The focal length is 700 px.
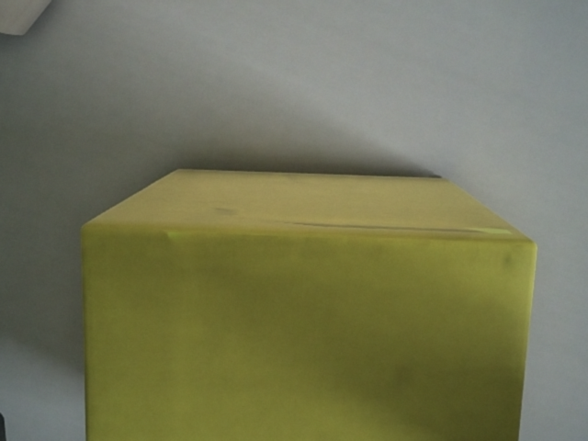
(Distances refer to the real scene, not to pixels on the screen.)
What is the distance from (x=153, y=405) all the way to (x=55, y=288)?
0.242 feet

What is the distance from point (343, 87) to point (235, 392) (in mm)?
77

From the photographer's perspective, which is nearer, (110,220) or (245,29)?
(110,220)

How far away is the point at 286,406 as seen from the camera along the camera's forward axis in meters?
0.094

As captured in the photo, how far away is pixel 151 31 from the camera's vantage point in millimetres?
148

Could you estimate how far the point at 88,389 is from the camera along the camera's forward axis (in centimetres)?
9.5

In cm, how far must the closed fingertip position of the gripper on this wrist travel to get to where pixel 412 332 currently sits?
2.2

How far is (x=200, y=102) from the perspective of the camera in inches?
5.91

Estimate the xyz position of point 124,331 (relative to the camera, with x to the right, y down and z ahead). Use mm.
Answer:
(-23, 15, 93)

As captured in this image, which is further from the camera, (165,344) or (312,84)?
(312,84)

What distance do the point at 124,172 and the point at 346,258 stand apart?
0.079m

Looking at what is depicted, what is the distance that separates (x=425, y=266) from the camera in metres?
0.090

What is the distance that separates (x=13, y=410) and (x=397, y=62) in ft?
0.390

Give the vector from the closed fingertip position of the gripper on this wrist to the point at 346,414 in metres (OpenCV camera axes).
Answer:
(0.005, -0.006, 0.004)

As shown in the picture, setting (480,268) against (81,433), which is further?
(81,433)

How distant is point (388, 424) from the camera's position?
0.094 metres

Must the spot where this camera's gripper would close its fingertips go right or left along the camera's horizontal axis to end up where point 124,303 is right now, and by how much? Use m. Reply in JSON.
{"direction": "left", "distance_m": 0.024}

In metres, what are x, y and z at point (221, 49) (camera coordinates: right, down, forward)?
(-0.015, -0.036, 0.148)

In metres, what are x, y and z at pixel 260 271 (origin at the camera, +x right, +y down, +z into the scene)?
(-0.004, 0.007, 0.091)

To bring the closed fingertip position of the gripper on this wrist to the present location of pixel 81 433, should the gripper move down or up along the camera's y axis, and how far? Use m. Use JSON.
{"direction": "down", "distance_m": 0.019}

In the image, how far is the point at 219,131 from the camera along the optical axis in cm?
15.1

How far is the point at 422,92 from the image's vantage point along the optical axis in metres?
0.148

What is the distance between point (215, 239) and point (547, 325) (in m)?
0.096

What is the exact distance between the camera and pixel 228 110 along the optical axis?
0.493 feet
